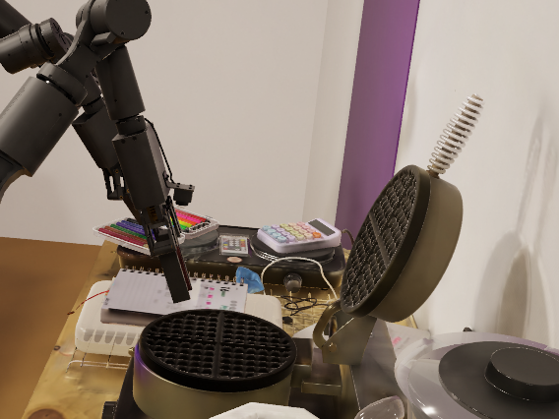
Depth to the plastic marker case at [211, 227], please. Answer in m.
1.79

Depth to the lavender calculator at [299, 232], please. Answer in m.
1.77

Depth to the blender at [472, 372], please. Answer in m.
0.67

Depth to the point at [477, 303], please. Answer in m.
1.26

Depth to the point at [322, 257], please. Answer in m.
1.74

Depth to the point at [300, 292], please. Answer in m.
1.72

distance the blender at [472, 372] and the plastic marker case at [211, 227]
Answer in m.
1.15

